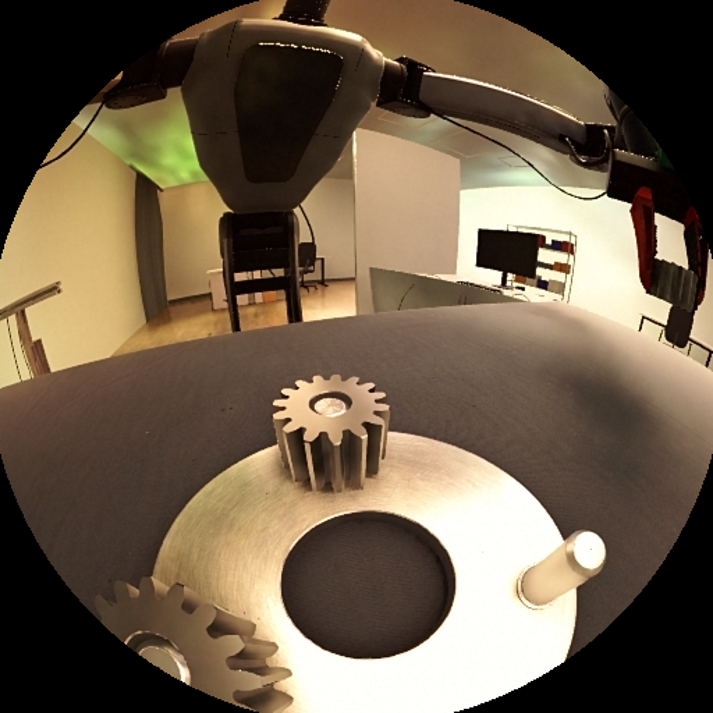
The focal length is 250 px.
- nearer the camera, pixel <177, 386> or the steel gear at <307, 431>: the steel gear at <307, 431>
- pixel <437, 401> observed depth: 0.15 m
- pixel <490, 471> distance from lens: 0.09 m
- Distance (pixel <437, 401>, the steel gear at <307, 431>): 0.10 m
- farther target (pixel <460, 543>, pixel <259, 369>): pixel <259, 369>
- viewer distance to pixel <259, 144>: 0.29 m
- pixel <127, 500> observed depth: 0.07 m
